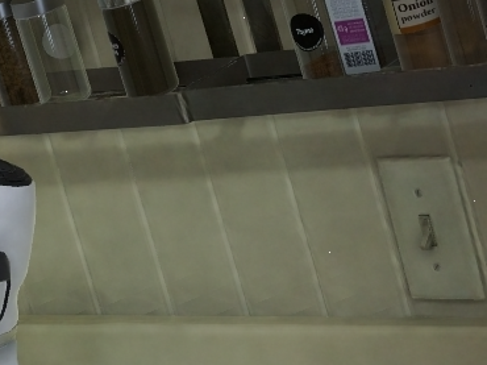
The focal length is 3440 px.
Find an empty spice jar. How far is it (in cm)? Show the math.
Position in the image: (51, 45)
Opposite edges: (28, 66), (78, 51)
Span in pixels = sqrt((78 - 28)^2 + (66 - 51)^2) = 52 px
Actual span ≈ 4.2 cm
Depth = focal length * actual span / span in pixels = 3440 * 4.2 / 52 = 277.8 cm
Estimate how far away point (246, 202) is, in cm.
274.1
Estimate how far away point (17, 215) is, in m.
2.628
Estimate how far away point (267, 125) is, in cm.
269.0
